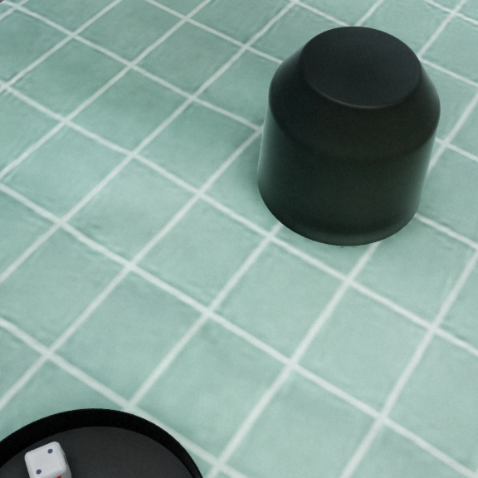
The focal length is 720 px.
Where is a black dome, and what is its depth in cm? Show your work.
Pixel: (334, 153)
Endpoints: (326, 243), (369, 27)
Size in the image = √((369 - 326)² + (243 - 27)²) = 220 px
Actual size ≈ 8.9 cm
Depth = focal length · actual size / size in the image = 720 · 8.9 / 220 = 29.1 cm
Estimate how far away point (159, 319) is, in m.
0.280
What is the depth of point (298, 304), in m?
0.289
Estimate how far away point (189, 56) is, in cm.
36.9
